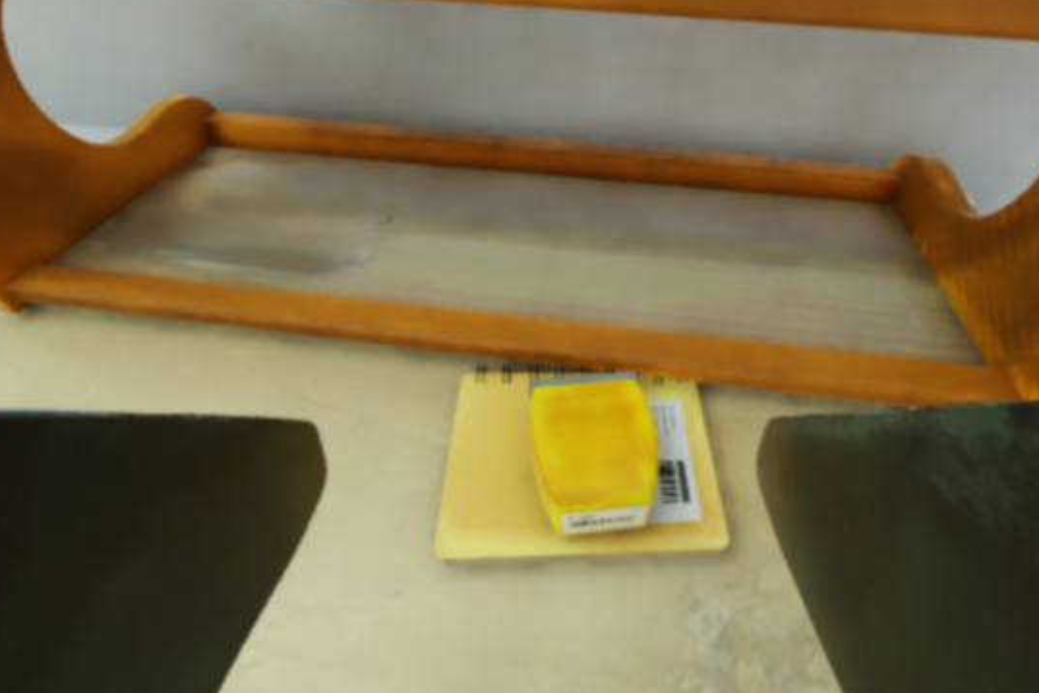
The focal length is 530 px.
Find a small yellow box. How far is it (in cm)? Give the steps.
Pixel: (571, 457)
Edge pixels: (587, 375), (603, 530)
Span in the image = sqrt((603 - 587)**2 + (530 - 375)**2) = 156 px
True span ~ 5.6 cm
Distance from the camera = focal length * true span / span in the image = 530 * 5.6 / 156 = 19.0 cm
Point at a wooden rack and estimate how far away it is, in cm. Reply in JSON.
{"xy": [190, 221], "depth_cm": 30.3}
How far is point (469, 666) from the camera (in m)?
0.163
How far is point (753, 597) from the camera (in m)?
0.178
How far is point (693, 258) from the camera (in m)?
0.285
